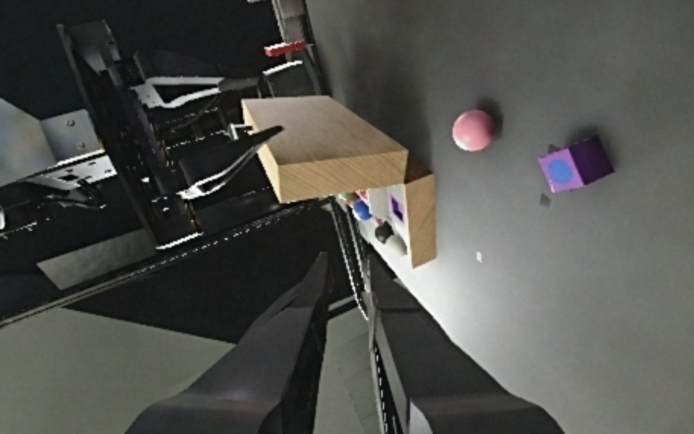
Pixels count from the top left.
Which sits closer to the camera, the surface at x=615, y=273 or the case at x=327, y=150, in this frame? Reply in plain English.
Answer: In the comparison between the surface at x=615, y=273 and the case at x=327, y=150, the closer to the camera is the surface at x=615, y=273.
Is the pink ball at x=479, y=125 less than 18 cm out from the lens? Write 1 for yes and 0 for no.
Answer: 0
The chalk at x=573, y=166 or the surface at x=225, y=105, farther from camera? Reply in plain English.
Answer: Out of the chalk at x=573, y=166 and the surface at x=225, y=105, the one further from the camera is the surface at x=225, y=105.
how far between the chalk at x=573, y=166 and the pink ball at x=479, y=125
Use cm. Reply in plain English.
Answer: The Euclidean distance from the chalk at x=573, y=166 to the pink ball at x=479, y=125 measures 7.5 cm.
